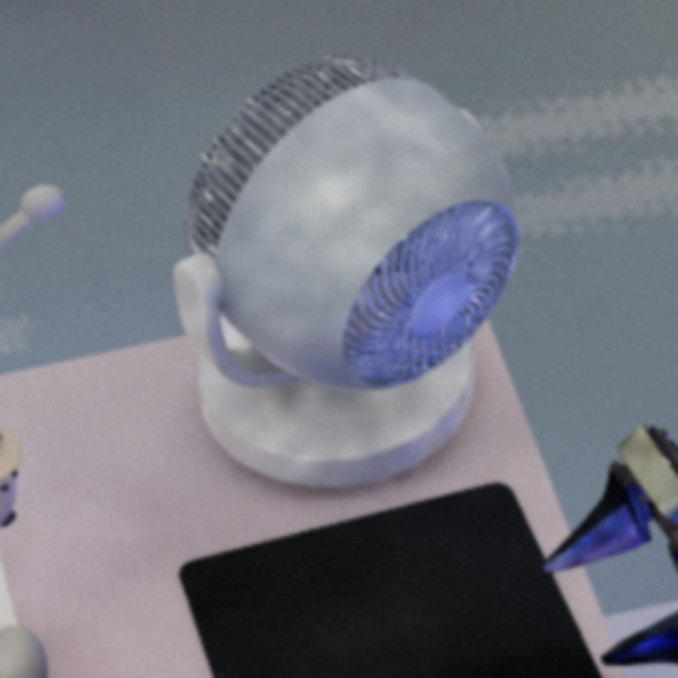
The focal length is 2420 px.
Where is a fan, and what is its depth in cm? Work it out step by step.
Location: (361, 331)
Edge pixels: (270, 476), (403, 69)
Span in pixels = sqrt((403 - 270)^2 + (476 - 69)^2) = 428 px
Physical span ≈ 32.0 cm
Distance from the camera = focal length * physical span / span in pixels = 2420 * 32.0 / 428 = 180.9 cm
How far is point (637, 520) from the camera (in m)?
1.60
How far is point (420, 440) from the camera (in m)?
1.82
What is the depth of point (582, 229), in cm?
310.4
